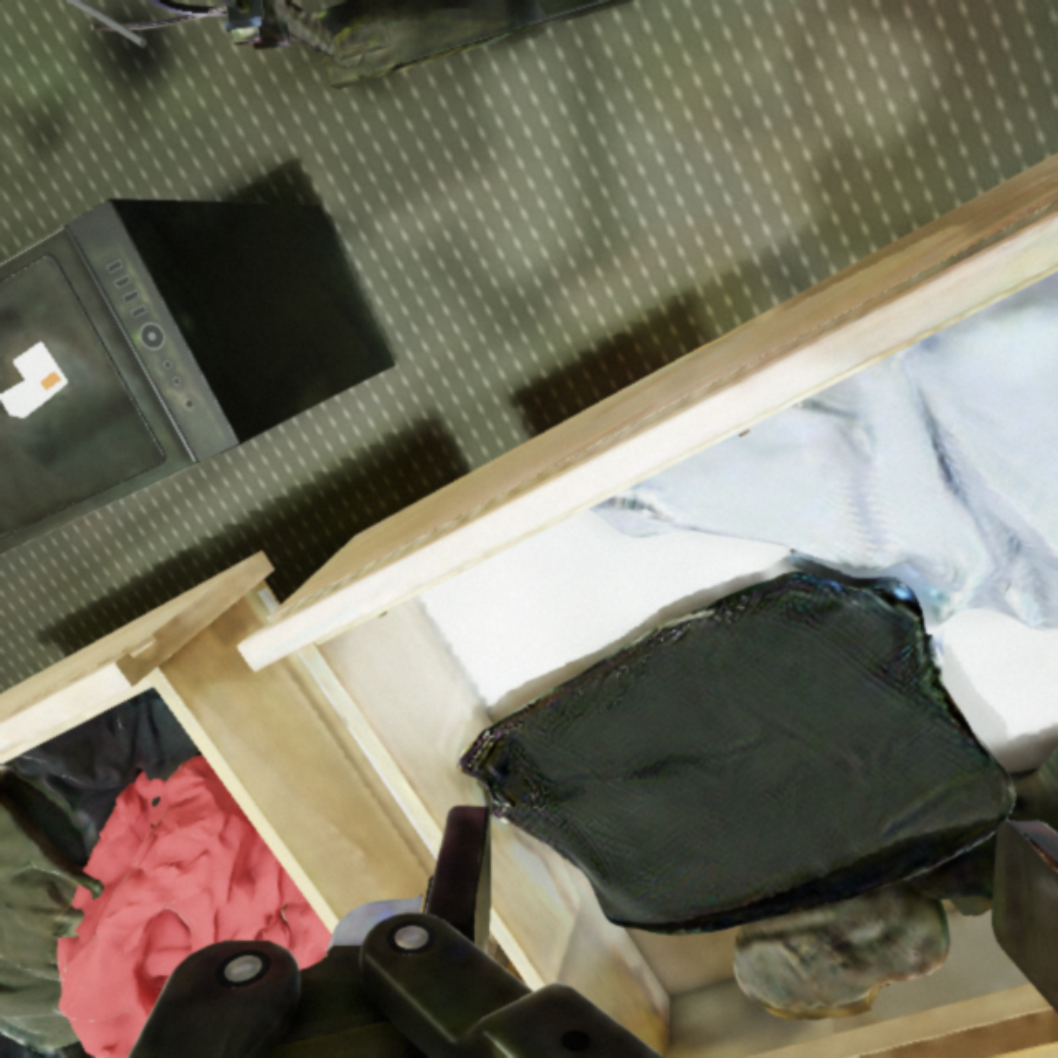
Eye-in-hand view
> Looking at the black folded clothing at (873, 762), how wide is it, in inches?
11.9 inches
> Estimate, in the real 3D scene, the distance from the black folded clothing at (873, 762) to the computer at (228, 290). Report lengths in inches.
28.1 inches
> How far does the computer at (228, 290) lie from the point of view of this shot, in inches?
34.1 inches
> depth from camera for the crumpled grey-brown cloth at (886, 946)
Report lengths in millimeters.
597 millimeters
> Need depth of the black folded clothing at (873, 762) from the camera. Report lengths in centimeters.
60.0 centimeters
